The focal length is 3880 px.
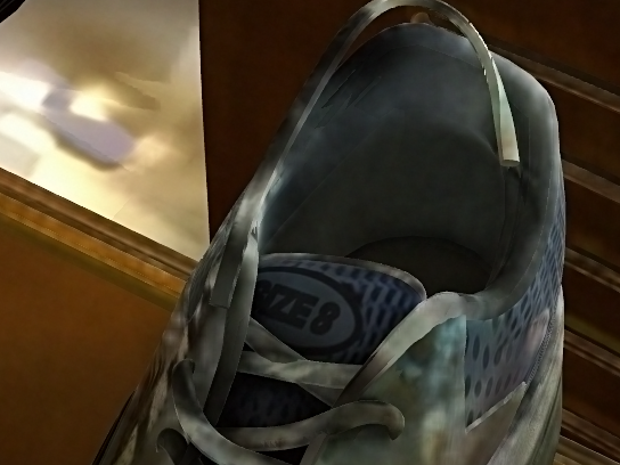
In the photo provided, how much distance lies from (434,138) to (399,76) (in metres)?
0.034

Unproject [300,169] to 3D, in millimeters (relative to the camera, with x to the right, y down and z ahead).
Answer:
(-2, -14, 843)

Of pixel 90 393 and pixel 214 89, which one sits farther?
pixel 214 89

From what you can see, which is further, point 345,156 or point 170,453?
point 345,156

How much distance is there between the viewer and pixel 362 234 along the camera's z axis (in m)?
0.896

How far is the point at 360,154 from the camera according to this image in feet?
2.840

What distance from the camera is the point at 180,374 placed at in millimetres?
779

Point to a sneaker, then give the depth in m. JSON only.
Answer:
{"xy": [344, 402], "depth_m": 0.768}

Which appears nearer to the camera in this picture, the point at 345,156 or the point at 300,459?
the point at 300,459

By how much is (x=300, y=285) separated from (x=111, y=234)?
0.726m

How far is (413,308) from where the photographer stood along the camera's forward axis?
783 millimetres

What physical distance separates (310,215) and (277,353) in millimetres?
92

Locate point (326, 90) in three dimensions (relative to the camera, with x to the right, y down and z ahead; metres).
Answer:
(0.004, -0.031, 0.843)

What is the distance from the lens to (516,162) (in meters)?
0.822

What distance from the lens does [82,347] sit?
91.4cm

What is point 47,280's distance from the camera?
3.044 feet

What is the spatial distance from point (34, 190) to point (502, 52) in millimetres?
206

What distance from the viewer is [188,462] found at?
2.543 feet
